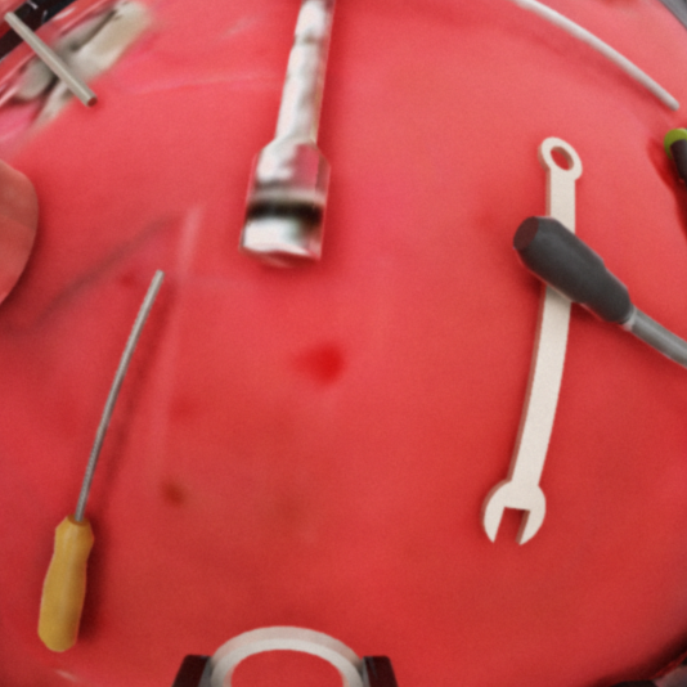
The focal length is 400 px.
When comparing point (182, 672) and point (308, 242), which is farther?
point (308, 242)

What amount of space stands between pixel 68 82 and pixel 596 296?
21.3 centimetres

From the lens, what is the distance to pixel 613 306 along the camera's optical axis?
0.113 m

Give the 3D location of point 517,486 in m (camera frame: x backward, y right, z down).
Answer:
(-0.118, 0.058, 0.045)

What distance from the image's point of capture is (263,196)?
101mm

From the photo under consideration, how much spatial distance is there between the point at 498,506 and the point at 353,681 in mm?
71

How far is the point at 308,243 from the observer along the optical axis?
10.3 cm

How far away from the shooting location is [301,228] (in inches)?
3.99

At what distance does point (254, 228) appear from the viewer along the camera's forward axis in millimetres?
101

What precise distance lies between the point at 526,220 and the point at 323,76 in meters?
0.079

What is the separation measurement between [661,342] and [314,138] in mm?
137

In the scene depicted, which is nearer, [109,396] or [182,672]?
[182,672]

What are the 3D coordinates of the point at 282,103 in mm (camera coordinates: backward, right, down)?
(-111, -17, -76)

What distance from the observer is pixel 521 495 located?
11.8cm

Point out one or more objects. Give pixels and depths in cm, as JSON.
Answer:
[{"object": "off-white ring", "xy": [232, 652], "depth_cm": 7.0}, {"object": "silver long socket bar", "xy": [297, 229], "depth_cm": 10.1}, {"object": "combination wrench", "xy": [511, 492], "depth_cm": 11.8}, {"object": "small screwdriver", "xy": [61, 579], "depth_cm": 9.2}]

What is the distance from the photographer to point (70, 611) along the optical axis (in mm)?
92

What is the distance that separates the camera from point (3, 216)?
3.71 inches
